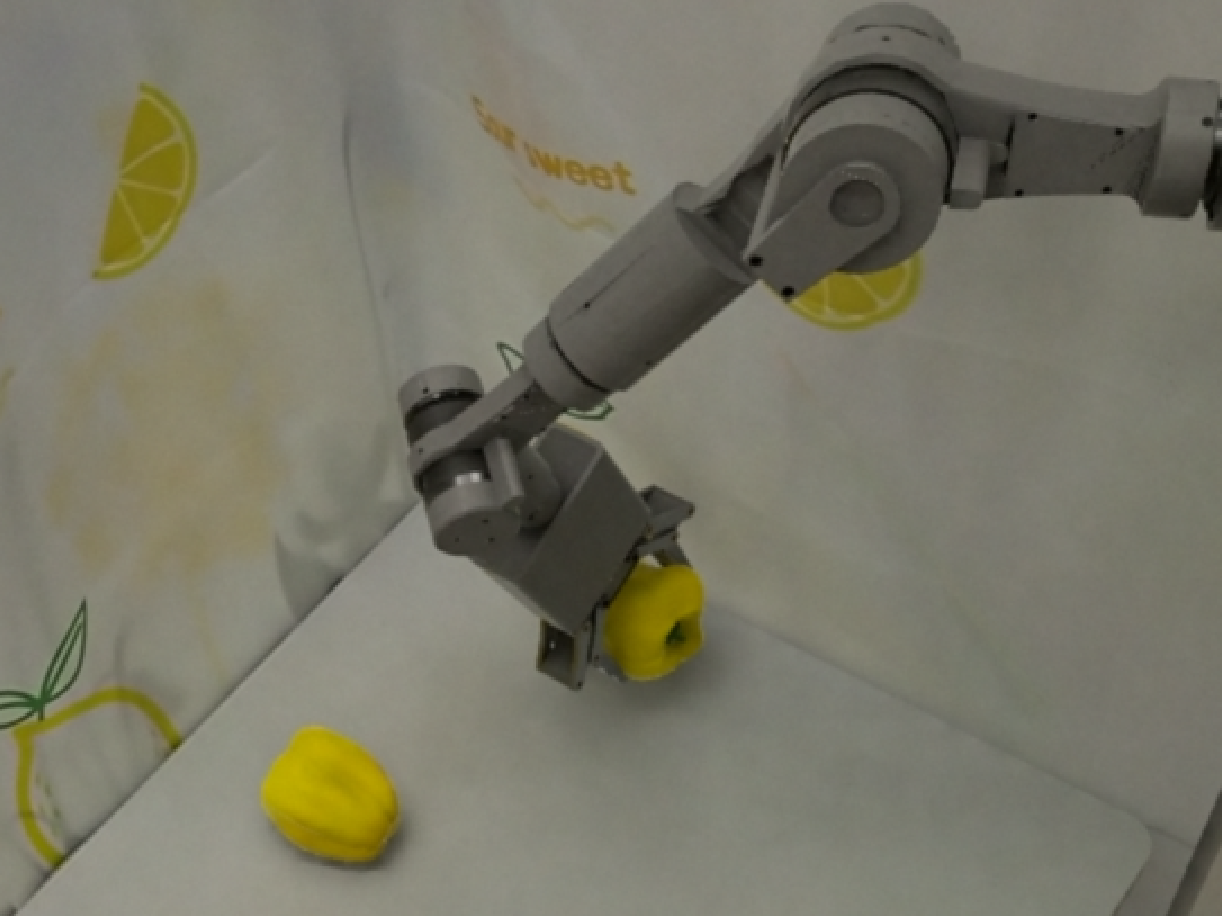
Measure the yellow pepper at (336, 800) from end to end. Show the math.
Physical size ≈ 9.3 cm
Opposite edges: (276, 760), (391, 837)
Size in the image = √((391 − 276)² + (837 − 760)²) = 138 px
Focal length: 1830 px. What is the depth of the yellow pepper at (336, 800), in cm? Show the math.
Distance from the camera = focal length × physical size ÷ size in the image = 1830 × 9.3 ÷ 138 = 123.3 cm
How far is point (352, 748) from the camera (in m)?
1.202
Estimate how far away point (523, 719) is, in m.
1.282
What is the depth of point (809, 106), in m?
0.703
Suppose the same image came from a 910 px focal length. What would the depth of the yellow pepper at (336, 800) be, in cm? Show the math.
Distance from the camera = focal length × physical size ÷ size in the image = 910 × 9.3 ÷ 138 = 61.3 cm
